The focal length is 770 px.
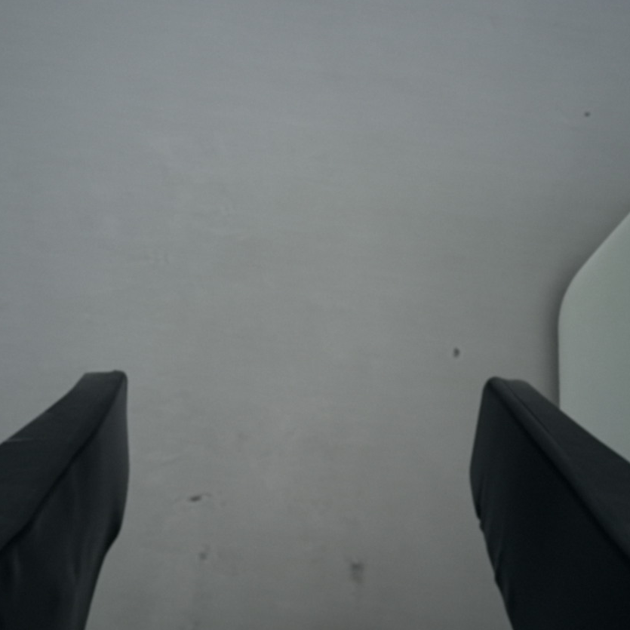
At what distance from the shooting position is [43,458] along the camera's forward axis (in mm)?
93

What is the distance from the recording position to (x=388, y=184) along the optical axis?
36.7cm

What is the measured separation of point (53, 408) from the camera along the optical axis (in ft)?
0.349

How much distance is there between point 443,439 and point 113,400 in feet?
0.822

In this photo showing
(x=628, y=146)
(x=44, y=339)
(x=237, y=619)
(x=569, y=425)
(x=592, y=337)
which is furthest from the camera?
(x=628, y=146)

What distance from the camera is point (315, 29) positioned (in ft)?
1.255

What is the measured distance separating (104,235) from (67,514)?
28.1 centimetres

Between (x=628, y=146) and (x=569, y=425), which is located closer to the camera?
(x=569, y=425)

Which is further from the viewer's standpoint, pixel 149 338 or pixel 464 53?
pixel 464 53

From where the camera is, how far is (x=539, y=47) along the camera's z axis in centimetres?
38.3

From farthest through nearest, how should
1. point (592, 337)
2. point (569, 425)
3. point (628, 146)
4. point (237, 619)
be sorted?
point (628, 146), point (237, 619), point (592, 337), point (569, 425)

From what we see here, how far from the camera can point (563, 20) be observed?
1.269 feet

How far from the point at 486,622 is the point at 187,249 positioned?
0.211 meters

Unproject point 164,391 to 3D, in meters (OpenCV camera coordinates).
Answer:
(-0.067, 0.035, 0.344)

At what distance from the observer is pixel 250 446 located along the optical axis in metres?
0.340

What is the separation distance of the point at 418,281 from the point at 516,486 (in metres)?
0.255

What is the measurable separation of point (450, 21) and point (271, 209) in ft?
0.434

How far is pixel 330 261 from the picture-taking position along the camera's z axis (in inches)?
14.12

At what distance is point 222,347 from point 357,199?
0.310 ft

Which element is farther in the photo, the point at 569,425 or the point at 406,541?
the point at 406,541

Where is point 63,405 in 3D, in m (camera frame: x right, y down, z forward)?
(-0.035, 0.013, 0.108)

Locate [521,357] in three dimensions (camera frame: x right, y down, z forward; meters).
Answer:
(0.094, 0.019, 0.352)

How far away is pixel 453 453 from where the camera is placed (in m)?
0.342
